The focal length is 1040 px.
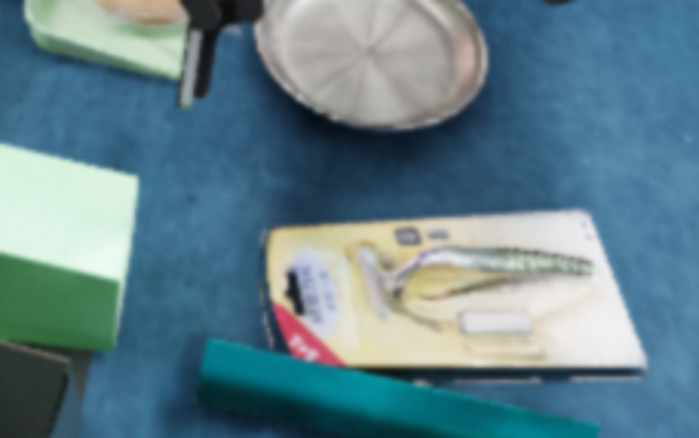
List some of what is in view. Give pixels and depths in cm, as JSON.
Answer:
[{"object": "packaged razor", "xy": [443, 301], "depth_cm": 53.8}, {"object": "green block", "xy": [16, 243], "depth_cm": 43.0}, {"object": "silver plate", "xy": [363, 53], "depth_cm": 63.2}]

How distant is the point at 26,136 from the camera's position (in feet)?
1.811

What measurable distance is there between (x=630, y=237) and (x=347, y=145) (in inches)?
6.39

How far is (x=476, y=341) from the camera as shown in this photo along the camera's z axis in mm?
526

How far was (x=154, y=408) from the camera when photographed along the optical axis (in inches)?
19.02

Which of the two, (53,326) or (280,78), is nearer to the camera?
(53,326)

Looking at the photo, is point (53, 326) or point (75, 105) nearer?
point (53, 326)

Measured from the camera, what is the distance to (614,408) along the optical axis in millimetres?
536

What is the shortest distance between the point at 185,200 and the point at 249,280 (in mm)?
58

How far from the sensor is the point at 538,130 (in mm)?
628

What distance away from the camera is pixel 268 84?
60.7 centimetres

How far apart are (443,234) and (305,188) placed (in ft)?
0.255

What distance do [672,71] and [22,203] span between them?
1.387ft

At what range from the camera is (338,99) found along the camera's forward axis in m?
0.608

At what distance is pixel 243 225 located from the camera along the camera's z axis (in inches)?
21.64

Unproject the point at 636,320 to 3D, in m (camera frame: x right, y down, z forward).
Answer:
(0.148, 0.053, 0.568)

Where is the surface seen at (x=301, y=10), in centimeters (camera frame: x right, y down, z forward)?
(-3.0, -12.9, 64.2)
